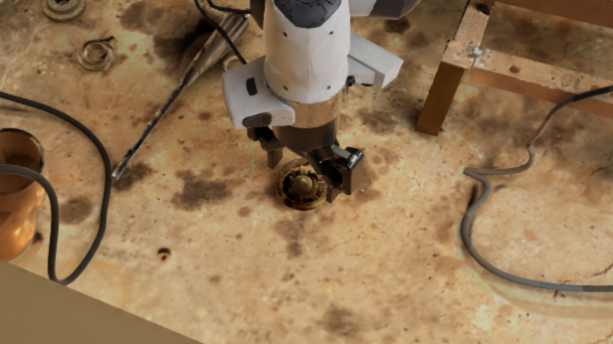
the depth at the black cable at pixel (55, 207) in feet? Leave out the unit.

4.0

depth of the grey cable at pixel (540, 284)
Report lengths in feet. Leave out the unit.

4.8

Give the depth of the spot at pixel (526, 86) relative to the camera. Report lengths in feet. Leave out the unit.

4.8

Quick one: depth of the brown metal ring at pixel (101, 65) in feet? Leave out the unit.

5.4

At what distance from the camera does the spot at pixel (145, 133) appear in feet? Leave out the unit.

5.1

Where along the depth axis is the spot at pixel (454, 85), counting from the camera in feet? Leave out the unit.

4.9

